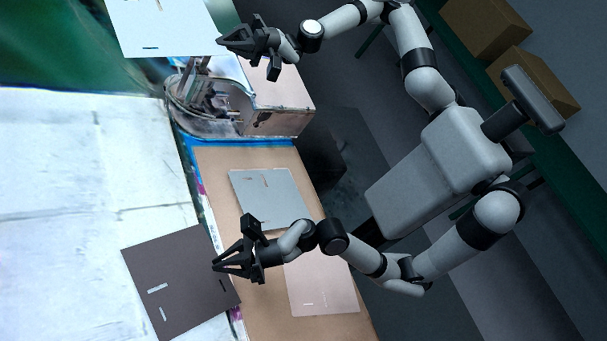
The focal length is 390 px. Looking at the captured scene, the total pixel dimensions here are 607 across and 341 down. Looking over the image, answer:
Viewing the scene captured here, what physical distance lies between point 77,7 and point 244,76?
21.96 inches

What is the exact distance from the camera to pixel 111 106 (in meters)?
1.011

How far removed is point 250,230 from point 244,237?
0.087 m

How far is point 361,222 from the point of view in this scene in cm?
236.4

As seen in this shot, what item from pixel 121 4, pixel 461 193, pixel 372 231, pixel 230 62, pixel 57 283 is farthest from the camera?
pixel 372 231

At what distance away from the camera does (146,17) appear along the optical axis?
2.626 feet

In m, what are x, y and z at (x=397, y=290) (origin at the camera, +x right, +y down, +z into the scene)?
(0.221, 0.282, 0.922)

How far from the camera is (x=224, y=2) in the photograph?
158.1 cm

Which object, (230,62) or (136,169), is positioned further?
(230,62)

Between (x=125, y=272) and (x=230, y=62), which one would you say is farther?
(x=230, y=62)

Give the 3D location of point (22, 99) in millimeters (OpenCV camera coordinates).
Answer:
(-642, -164, 901)

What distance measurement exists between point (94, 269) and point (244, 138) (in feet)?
1.823

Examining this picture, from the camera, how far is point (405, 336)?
6.704 ft

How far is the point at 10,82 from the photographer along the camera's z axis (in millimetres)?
919

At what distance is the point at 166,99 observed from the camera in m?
1.112

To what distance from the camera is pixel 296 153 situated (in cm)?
128.0

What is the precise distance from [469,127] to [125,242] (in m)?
0.809
